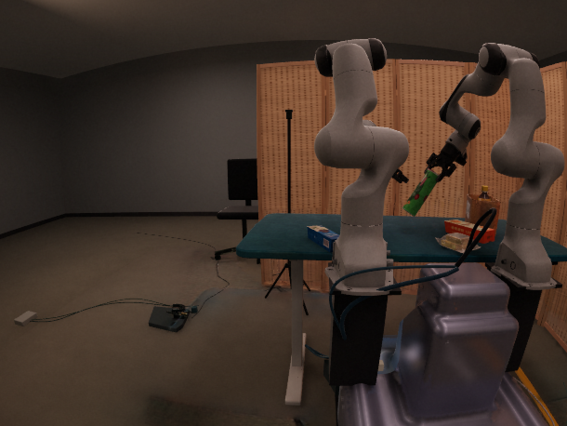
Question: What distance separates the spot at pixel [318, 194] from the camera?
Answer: Around 2.37 m.

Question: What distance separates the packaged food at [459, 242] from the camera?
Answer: Around 1.01 m.

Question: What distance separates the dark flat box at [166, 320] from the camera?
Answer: Around 1.92 m.

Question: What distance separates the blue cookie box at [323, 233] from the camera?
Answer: Around 1.12 m.

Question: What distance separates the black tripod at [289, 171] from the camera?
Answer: Around 2.17 m.

